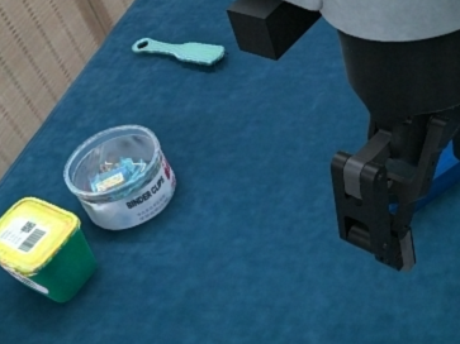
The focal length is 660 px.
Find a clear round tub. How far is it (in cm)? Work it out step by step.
Location: (104, 211)
Endpoints: (90, 218), (174, 176)
Size in pixels = sqrt((174 - 90)^2 + (218 - 176)^2) = 94 px
True size ≈ 10.1 cm
Depth = focal length * true size / size in pixels = 660 * 10.1 / 94 = 70.9 cm
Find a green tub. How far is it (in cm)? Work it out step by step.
Location: (74, 276)
Endpoints: (26, 286), (92, 253)
Size in pixels = sqrt((92 - 26)^2 + (286 - 253)^2) = 74 px
True size ≈ 7.6 cm
Depth = focal length * true size / size in pixels = 660 * 7.6 / 74 = 67.8 cm
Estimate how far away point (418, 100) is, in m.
0.297
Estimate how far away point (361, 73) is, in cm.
30.4
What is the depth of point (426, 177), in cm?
33.5
